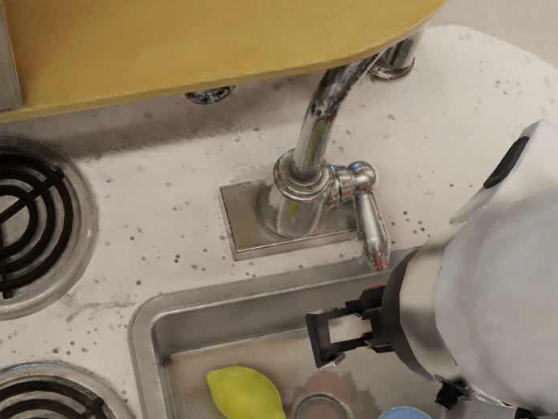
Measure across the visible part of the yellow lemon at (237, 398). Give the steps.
True size ≈ 4.3 cm
Opposite edges: (216, 405), (276, 388)
Size in pixels = sqrt((276 - 216)^2 + (405 - 388)^2) = 62 px
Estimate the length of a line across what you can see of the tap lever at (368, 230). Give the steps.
True size ≈ 7.6 cm
Opposite edges: (353, 161), (378, 271)
Size in pixels = sqrt((378 - 353)^2 + (271 - 161)^2) = 113 px
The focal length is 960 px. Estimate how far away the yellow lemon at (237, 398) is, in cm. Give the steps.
Depth = focal length * true size / size in pixels = 960 * 4.3 / 62 = 66.6 cm
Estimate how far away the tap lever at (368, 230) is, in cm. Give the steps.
Depth = focal length * true size / size in pixels = 960 * 7.6 / 113 = 64.6 cm
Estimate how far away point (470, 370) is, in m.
0.386
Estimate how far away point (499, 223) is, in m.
0.355
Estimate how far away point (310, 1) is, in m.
0.458
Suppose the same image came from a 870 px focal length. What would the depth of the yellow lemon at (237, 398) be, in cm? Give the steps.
Depth = focal length * true size / size in pixels = 870 * 4.3 / 62 = 60.3 cm
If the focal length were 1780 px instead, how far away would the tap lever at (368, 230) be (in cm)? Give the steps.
Depth = focal length * true size / size in pixels = 1780 * 7.6 / 113 = 119.7 cm
